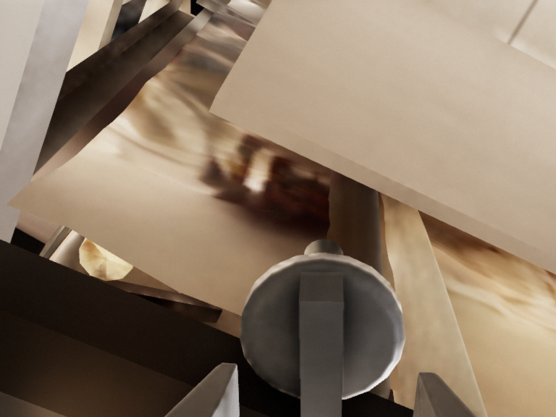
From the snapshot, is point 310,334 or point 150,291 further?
point 150,291

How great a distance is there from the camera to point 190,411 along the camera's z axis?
0.089 metres

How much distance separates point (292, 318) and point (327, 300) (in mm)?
15

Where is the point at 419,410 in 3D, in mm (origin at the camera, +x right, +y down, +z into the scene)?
(23, 33, 106)

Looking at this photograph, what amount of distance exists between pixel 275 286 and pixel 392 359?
1.14 inches

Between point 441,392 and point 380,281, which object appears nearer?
point 441,392

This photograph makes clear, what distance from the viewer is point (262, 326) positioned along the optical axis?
12.9cm

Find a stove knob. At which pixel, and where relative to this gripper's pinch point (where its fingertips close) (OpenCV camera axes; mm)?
[327, 331], offset (1, -10, 5)

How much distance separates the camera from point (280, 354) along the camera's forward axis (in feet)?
0.432

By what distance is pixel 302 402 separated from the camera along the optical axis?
0.411 feet

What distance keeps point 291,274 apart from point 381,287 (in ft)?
0.059

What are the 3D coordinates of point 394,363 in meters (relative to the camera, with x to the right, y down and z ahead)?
(0.024, 0.032, 0.133)

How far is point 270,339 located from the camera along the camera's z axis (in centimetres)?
13.0

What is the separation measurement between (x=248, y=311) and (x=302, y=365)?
1.6cm

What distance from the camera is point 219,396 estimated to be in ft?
0.311

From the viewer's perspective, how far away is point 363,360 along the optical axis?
131mm

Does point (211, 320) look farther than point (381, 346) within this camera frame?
Yes

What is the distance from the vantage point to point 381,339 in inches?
5.06
